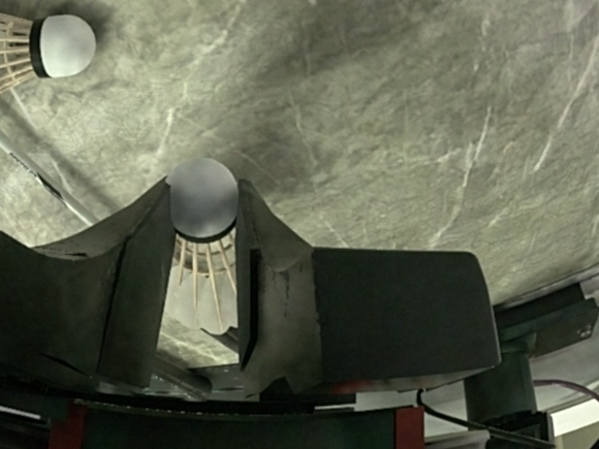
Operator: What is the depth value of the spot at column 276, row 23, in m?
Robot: ~0.147 m
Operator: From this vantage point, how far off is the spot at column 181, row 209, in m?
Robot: ~0.126 m
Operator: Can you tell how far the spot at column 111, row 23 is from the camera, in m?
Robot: ~0.142 m
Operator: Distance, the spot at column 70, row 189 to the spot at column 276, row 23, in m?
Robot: ~0.160 m
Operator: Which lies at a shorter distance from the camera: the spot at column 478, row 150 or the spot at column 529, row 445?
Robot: the spot at column 478, row 150
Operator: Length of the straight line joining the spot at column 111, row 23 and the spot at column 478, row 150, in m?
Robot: ~0.184 m
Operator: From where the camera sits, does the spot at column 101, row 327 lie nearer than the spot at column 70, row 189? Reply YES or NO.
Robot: YES
